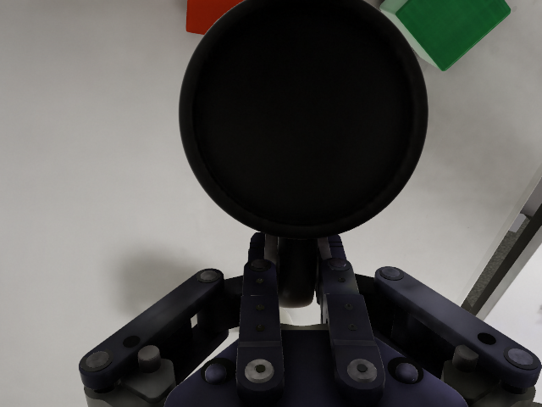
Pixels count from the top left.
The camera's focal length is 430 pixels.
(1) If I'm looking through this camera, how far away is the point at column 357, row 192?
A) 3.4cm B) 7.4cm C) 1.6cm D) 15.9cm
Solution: D)
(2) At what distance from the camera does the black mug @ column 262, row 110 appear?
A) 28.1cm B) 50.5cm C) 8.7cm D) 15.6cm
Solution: D)
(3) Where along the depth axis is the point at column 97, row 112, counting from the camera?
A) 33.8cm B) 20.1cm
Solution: A)
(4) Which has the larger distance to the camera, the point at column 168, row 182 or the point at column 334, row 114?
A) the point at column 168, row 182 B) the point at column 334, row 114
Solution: A)
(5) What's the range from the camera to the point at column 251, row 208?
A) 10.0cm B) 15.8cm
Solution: B)
